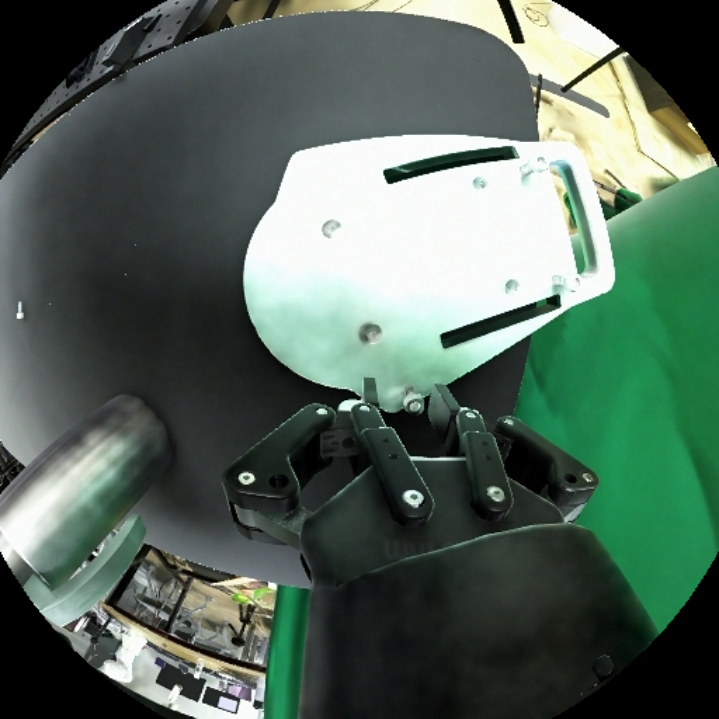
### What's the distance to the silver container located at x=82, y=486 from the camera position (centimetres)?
Approximately 11.7 centimetres.

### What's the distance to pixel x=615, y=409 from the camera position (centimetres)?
Approximately 20.4 centimetres.

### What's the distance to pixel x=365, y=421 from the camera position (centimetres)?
Approximately 11.0 centimetres.

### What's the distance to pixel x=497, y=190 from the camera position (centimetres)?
Approximately 14.4 centimetres.

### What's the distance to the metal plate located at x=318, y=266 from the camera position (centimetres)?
Approximately 16.4 centimetres.

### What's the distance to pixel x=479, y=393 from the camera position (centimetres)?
Approximately 21.0 centimetres.

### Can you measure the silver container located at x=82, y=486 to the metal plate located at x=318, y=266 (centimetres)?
Approximately 23.6 centimetres.

